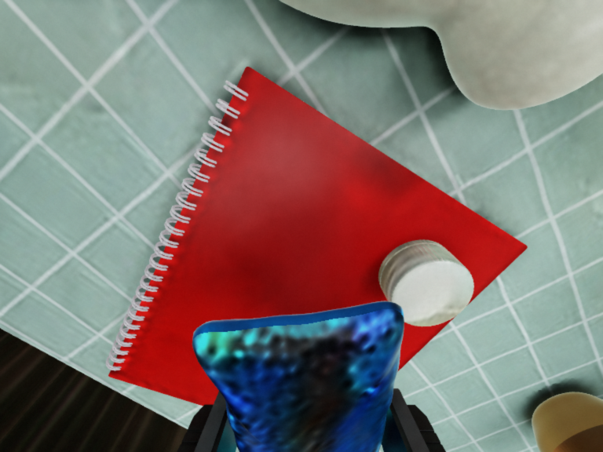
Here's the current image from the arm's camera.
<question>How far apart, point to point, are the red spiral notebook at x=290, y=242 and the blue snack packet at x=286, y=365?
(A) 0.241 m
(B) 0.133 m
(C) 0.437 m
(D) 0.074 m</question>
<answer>D</answer>
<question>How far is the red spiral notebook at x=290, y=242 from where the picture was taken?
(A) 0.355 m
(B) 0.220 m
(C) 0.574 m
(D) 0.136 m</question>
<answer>D</answer>
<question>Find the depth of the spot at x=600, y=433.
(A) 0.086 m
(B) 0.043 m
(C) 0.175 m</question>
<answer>C</answer>
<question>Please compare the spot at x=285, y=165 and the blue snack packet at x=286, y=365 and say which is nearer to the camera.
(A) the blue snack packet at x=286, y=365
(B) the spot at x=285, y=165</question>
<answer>A</answer>
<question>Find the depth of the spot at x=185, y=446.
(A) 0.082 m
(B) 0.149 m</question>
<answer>A</answer>
